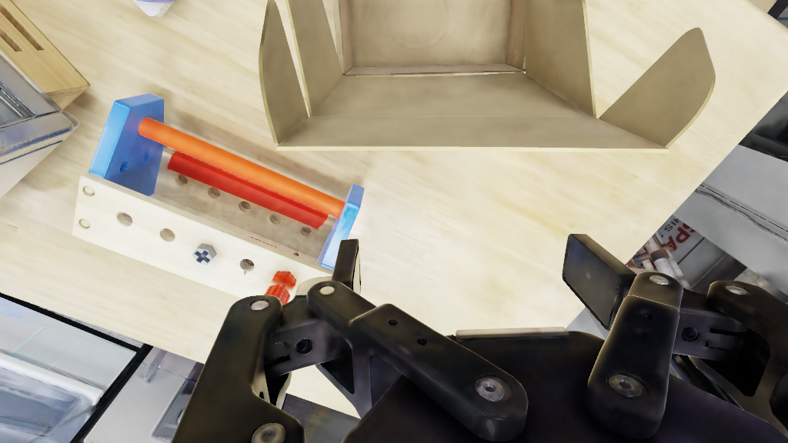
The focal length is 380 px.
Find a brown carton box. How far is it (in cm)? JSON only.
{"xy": [653, 115], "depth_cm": 18.5}
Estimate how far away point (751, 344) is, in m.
0.111
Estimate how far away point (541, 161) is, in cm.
46.0
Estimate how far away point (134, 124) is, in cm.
36.8
